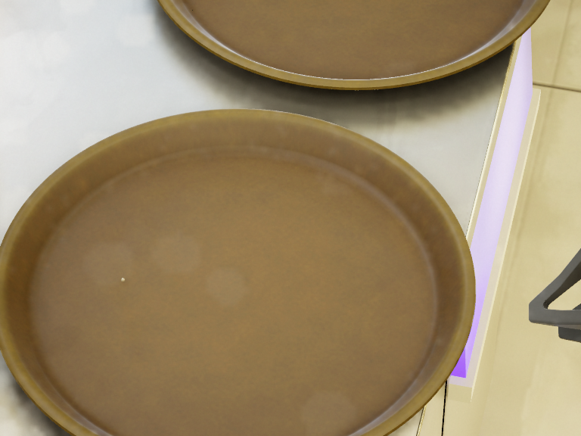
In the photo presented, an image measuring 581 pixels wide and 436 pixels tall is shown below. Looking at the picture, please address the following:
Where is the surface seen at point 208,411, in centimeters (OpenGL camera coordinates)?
(-5.7, -13.4, -154.2)

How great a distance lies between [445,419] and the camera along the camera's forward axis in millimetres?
1904

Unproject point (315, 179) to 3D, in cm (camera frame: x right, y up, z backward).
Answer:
(1.9, 2.9, -169.0)

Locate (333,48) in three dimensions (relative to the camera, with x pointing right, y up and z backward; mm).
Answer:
(35, 137, -1788)

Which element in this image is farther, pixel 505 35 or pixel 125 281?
pixel 505 35

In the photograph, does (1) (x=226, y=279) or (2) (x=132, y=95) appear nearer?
(1) (x=226, y=279)

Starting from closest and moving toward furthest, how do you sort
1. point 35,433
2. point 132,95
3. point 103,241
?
point 35,433 < point 103,241 < point 132,95

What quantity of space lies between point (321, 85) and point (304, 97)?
31 millimetres

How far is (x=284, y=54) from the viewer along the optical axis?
70.17 inches

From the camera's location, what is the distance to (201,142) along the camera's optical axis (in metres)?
1.707

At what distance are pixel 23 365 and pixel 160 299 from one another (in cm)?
12.1

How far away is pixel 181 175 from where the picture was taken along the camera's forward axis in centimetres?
169.3

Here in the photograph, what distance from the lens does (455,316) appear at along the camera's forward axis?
1.578 meters

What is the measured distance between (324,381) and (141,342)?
135 millimetres

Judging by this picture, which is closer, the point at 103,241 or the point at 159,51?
the point at 103,241

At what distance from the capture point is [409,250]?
5.384 ft

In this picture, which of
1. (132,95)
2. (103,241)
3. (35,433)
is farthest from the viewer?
(132,95)

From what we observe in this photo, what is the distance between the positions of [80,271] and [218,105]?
20.1cm

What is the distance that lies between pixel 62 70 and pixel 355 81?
23.8cm

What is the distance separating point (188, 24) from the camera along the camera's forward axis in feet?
5.821

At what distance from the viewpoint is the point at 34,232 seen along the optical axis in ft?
5.376

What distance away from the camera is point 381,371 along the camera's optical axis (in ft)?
5.135

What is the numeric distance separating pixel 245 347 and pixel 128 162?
0.198 metres
